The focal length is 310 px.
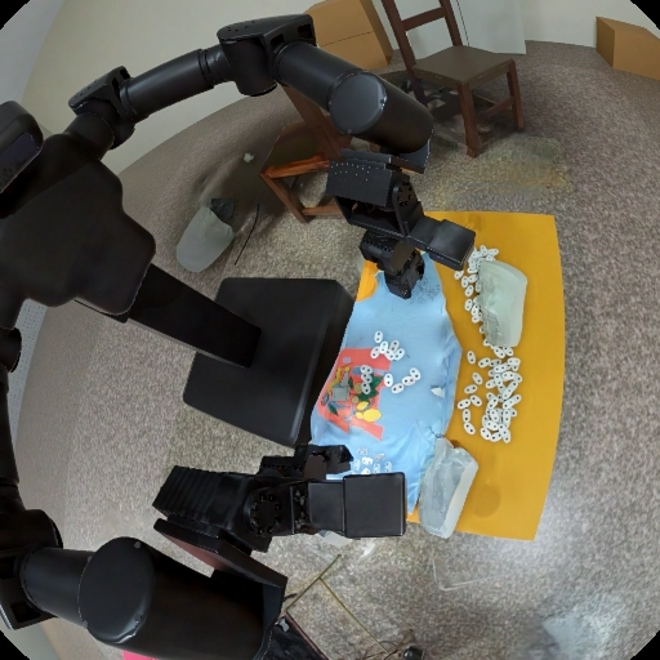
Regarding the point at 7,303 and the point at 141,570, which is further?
the point at 7,303

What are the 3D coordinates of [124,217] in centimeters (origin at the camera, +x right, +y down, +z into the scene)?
(-37.1, -20.3, 44.3)

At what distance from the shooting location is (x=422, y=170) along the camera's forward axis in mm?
333

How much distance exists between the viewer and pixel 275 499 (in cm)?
17.9

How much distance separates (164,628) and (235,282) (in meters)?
1.216

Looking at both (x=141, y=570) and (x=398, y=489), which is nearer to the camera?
(x=141, y=570)

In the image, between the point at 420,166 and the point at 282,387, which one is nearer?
the point at 420,166

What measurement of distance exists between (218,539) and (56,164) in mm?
521

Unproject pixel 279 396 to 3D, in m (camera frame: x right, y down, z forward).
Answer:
(-0.159, 0.207, 0.937)

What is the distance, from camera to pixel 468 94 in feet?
3.050

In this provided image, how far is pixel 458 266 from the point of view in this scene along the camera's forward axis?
318 millimetres

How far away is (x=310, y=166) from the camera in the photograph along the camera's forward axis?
1076 mm

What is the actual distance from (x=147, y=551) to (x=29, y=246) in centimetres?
43.4

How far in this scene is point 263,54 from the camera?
312mm

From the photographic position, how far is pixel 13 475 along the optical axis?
0.203 m

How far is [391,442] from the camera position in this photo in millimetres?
480

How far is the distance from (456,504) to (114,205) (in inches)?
28.73
